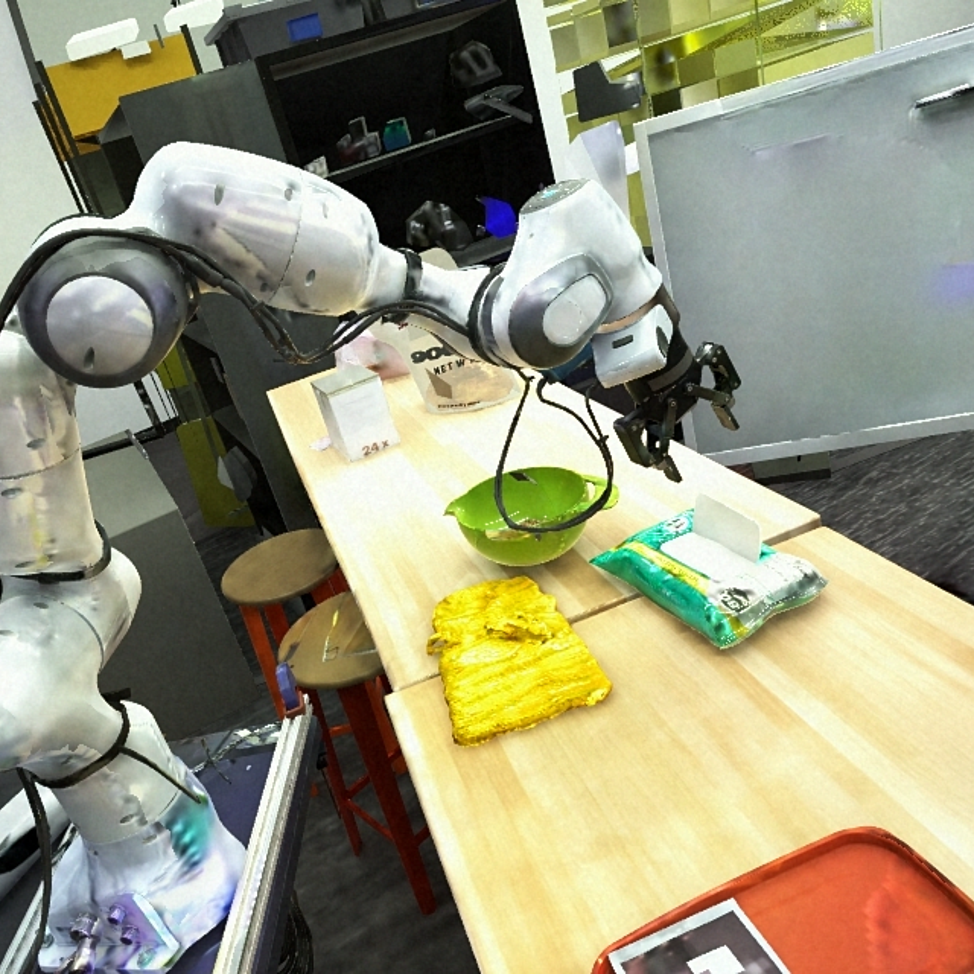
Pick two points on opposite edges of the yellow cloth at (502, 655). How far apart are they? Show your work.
Real size ≈ 16.5 cm
Edges: (441, 677), (573, 631)
Size in pixels = √((573 − 441)² + (677 − 631)²) = 140 px
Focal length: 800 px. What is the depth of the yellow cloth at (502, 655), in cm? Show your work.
Distance = focal length × real size ÷ size in pixels = 800 × 16.5 ÷ 140 = 94.3 cm
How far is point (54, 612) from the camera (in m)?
0.693
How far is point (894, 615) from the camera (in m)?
0.836
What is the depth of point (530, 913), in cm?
65.0
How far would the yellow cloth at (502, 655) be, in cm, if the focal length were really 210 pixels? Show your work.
Distance = focal length × real size ÷ size in pixels = 210 × 16.5 ÷ 140 = 24.8 cm
